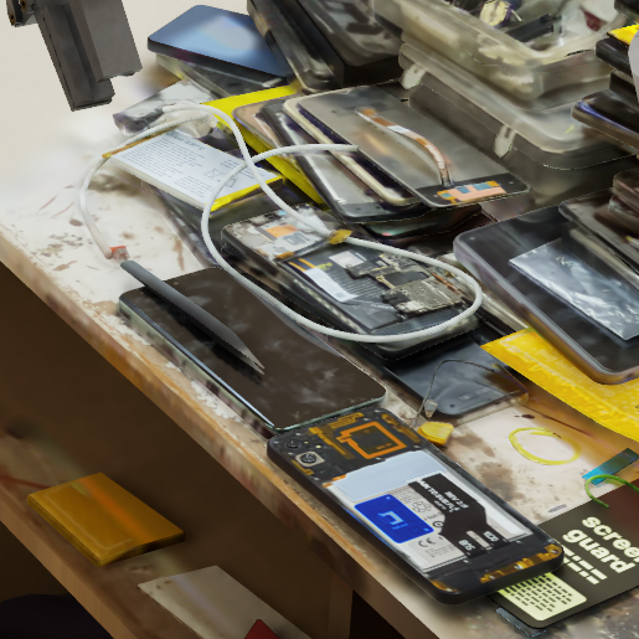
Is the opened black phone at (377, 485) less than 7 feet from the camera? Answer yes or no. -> yes
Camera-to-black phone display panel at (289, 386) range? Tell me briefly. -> Approximately 4.8 feet.
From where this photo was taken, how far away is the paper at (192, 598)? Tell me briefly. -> Around 5.3 feet.
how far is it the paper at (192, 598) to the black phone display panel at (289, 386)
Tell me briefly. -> approx 0.6 feet
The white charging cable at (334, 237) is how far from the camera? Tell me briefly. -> Close to 5.1 feet.
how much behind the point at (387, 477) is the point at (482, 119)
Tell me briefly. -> 0.7 feet.
